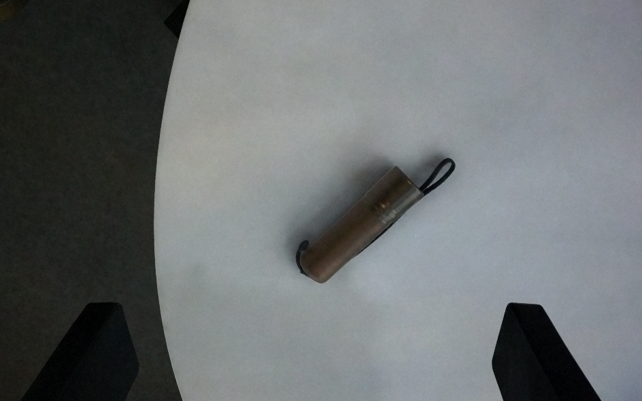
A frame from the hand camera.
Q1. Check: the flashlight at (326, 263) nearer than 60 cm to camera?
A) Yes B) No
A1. A

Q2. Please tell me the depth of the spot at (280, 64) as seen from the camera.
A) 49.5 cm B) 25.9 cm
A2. B

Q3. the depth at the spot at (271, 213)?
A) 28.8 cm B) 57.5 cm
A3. A

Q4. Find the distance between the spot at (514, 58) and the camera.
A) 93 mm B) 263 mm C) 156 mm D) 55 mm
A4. B

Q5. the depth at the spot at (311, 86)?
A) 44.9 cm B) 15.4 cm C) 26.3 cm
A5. C

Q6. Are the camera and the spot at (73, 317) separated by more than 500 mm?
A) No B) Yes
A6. B

